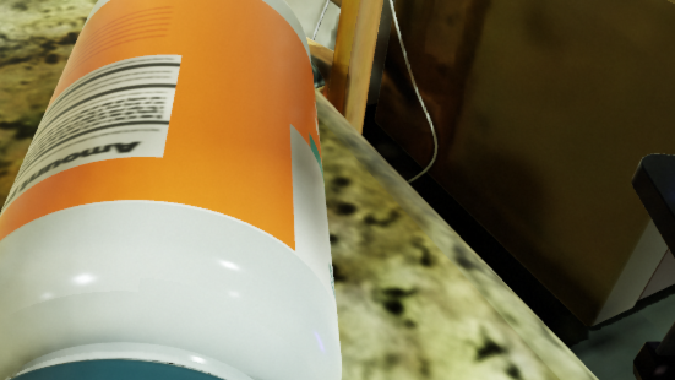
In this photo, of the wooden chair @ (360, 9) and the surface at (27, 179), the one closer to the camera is the surface at (27, 179).
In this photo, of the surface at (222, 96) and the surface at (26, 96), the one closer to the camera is the surface at (222, 96).
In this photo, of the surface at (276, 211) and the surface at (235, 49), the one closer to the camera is the surface at (276, 211).
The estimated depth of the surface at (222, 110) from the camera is 9.5cm.
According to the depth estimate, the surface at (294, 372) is 8.0cm from the camera.
